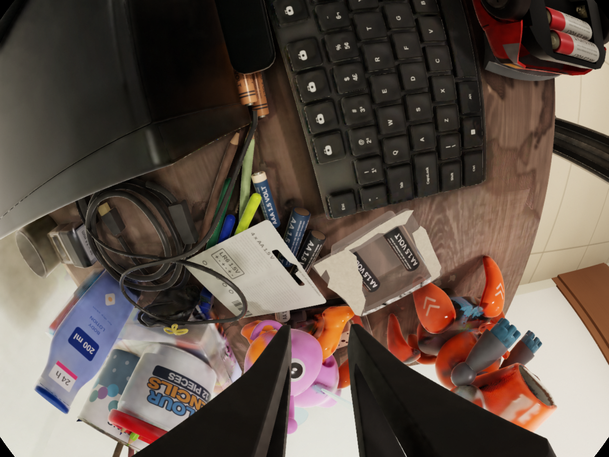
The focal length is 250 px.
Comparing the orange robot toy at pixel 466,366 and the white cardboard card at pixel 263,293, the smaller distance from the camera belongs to the orange robot toy.
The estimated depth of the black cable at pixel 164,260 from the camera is 14.3cm.
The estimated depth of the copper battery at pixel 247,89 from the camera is 13.1cm.
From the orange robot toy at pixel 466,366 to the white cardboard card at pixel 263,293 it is 16.9cm.
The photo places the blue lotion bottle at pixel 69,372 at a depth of 12.5cm.
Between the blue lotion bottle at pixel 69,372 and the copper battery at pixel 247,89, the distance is 26.5cm.
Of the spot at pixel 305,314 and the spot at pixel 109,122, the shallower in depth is the spot at pixel 109,122.
